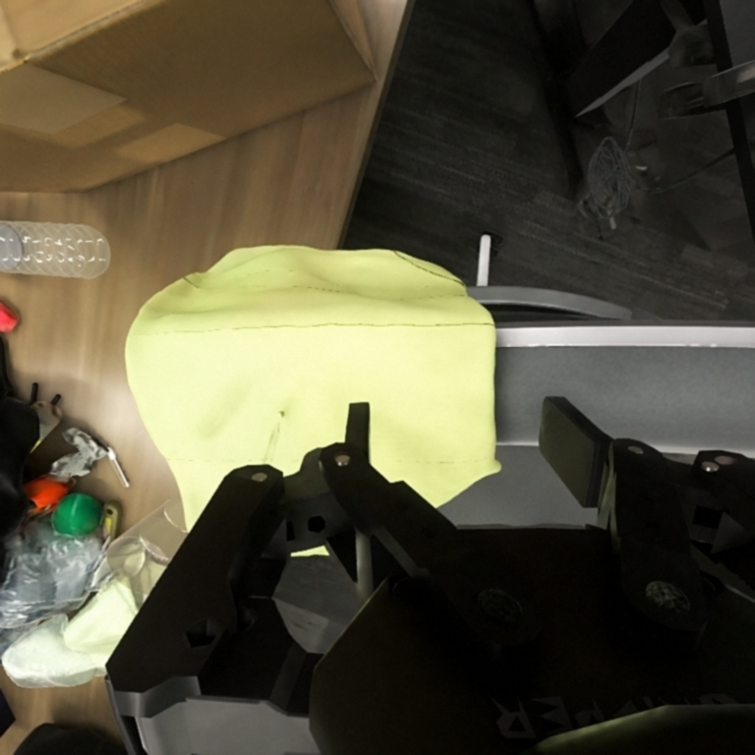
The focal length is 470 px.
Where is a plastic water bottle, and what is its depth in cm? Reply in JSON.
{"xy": [23, 246], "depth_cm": 50.6}
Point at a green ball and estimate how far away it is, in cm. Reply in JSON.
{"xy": [69, 517], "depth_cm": 64.8}
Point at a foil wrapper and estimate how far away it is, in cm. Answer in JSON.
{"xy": [87, 443], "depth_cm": 64.6}
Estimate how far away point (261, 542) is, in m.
0.102
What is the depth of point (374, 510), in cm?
9.0
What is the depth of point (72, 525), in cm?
65.2
